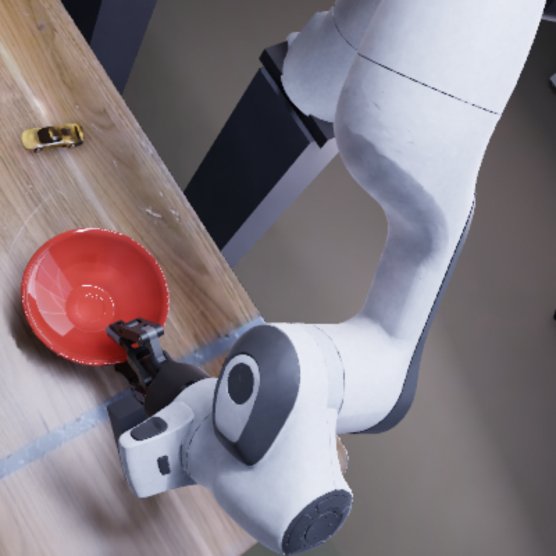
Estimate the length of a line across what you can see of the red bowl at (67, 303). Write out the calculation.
Real span ≈ 16.4 cm
Opposite edges: (41, 342), (144, 247)
Span in the image = √((144 - 41)² + (342 - 247)²) = 140 px
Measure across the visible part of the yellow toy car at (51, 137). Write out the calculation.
Real span ≈ 7.7 cm
Opposite edges: (22, 141), (84, 134)
Span in the image = √((84 - 22)² + (141 - 134)²) = 62 px
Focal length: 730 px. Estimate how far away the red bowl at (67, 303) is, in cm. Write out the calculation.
Depth = focal length · real span / span in the image = 730 · 16.4 / 140 = 85.5 cm
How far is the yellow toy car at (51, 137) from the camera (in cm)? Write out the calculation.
Depth = focal length · real span / span in the image = 730 · 7.7 / 62 = 90.7 cm
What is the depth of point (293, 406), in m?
0.554
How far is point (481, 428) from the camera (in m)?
2.088
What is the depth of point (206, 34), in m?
2.235
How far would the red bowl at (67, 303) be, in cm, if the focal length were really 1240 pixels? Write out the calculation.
Depth = focal length · real span / span in the image = 1240 · 16.4 / 140 = 145.3 cm
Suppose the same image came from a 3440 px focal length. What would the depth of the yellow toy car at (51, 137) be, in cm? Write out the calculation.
Depth = focal length · real span / span in the image = 3440 · 7.7 / 62 = 427.2 cm
